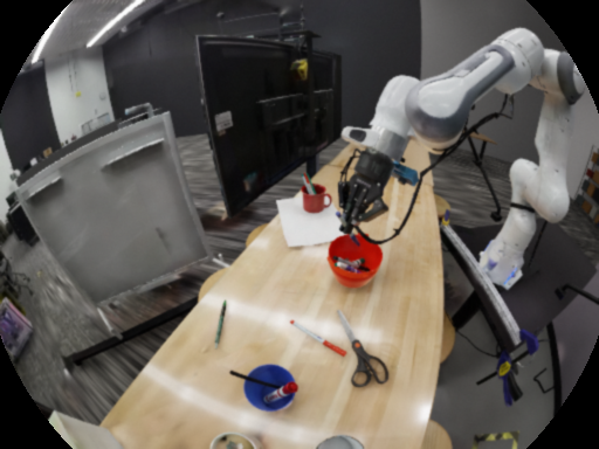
### Tell me how far into the scene the dark red mug at (x=317, y=200) sits, measured from the camera. In centimetres, please. Leave out the unit.
76.1

### How far is the scissors at (x=363, y=367) located from the dark red mug at (x=317, y=200) (centimetres)? Leave out the unit.
54.9

### which one is more distant the scissors at (x=363, y=367) or the surface at (x=463, y=230)
surface at (x=463, y=230)

